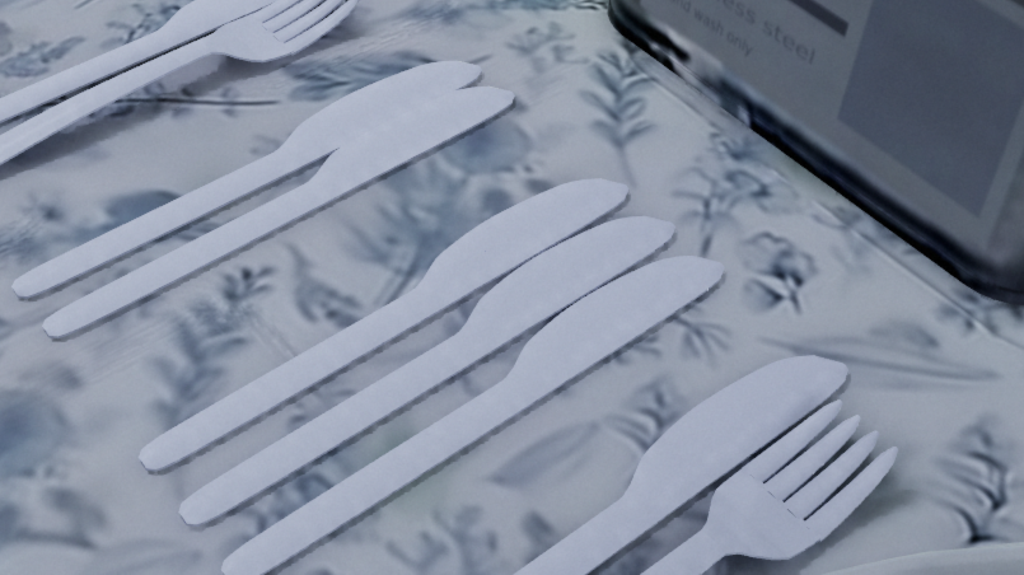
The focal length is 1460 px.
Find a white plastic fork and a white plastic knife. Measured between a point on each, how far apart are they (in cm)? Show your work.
White plastic fork: at (753, 527), depth ≈ 36.2 cm
White plastic knife: at (356, 122), depth ≈ 47.3 cm
Difference in the image plane ≈ 14.1 cm
Depth difference = 47.3 − 36.2 = 11.1 cm
Straight-line distance = √(difference in the image plane² + depth difference²) = √(14.1² + 11.1²) = 17.9 cm
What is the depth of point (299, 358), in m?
0.402
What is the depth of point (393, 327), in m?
0.410
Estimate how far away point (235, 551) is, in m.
0.359
